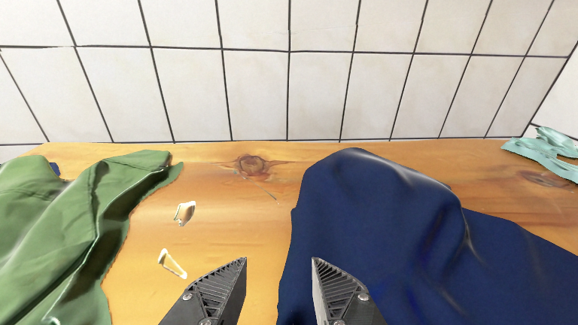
- How far away does the spot at pixel 561,276 sit from the point where this was shot?
- That's 25.9 centimeters.
- How much does the wrist need to advance for the fingertips to be even with the spot at pixel 137,164?
- 25.1 centimeters along the approach axis.
- what's the forward distance to the spot at pixel 39,259 from the fingertips along the gripper's pointing direction
- 6.6 centimeters in the pointing direction.
- In the end effector's frame, where vertically is the spot at pixel 561,276 compared with the gripper's line of pointing?
- Should be 5.4 centimeters down.
